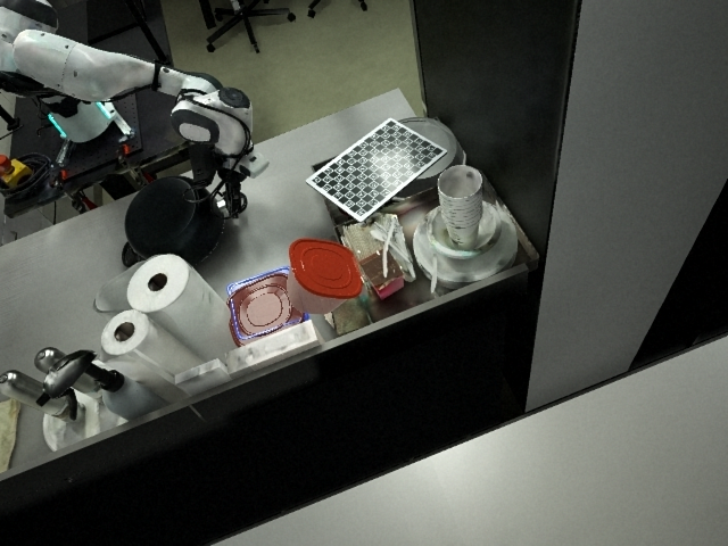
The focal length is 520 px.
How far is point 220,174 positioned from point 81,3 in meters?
1.585

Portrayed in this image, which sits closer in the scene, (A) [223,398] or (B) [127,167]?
(A) [223,398]

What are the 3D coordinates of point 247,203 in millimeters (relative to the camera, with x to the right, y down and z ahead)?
(-313, -188, 1402)

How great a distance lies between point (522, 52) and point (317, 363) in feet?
2.254

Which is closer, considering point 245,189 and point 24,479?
point 24,479

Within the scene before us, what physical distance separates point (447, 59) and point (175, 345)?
2.806 feet

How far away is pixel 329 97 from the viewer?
3.081 meters

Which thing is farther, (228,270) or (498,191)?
(228,270)

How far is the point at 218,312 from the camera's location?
3.617ft

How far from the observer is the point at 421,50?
1359 millimetres

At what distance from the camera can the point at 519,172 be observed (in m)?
1.030

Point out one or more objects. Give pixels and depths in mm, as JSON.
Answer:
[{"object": "spray bottle", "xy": [138, 399], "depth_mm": 1037}, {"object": "small white box", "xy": [214, 370], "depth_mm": 1009}, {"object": "plastic container", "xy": [304, 305], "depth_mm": 1090}]

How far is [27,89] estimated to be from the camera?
3.718ft

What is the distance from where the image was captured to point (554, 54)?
73.3 centimetres

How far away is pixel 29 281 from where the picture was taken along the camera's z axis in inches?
57.74

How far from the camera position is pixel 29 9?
109.0 centimetres

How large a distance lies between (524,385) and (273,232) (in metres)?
0.944

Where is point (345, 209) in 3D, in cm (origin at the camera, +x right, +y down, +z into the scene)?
(-4.4, -14.7, 121.6)
